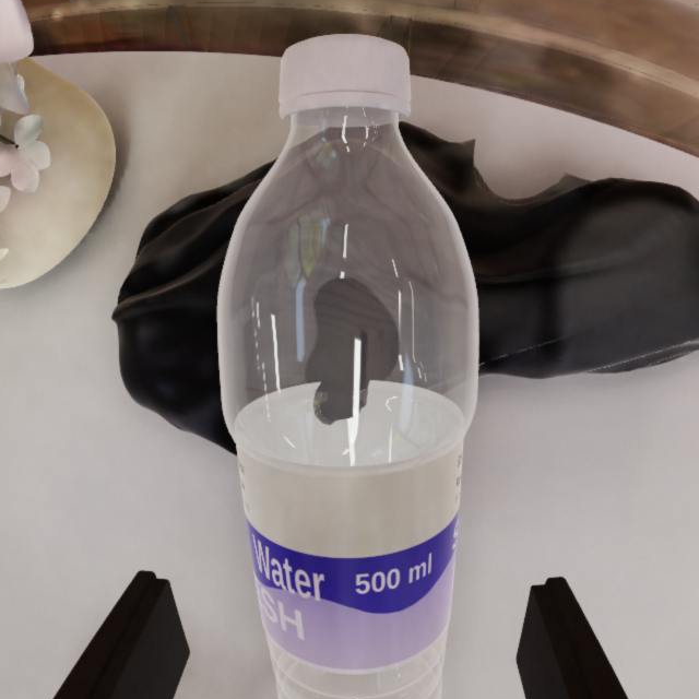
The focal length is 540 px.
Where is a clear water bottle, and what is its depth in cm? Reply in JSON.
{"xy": [364, 303], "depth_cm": 10.1}
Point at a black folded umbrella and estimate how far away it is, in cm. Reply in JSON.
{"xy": [642, 268], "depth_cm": 16.3}
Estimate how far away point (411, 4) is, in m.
0.228
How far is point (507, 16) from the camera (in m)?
0.221
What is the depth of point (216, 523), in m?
0.216
